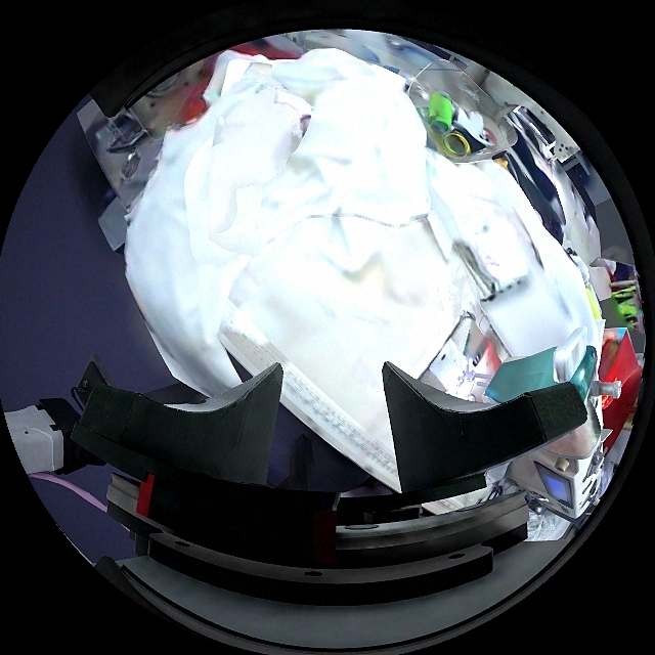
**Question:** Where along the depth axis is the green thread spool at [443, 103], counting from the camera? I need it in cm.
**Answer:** About 26.0 centimetres

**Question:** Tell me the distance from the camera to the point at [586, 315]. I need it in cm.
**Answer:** About 18.4 centimetres

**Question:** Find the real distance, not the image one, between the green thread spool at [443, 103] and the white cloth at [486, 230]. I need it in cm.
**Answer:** About 28.8 centimetres

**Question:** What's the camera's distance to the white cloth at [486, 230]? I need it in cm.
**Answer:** About 29.4 centimetres

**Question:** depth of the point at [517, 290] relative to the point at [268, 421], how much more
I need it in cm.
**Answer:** About 16.2 centimetres

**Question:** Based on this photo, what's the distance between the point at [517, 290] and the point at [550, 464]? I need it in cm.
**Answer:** About 26.2 centimetres

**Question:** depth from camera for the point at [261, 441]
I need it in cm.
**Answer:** About 10.2 centimetres

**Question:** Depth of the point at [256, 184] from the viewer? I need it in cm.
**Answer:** About 23.2 centimetres

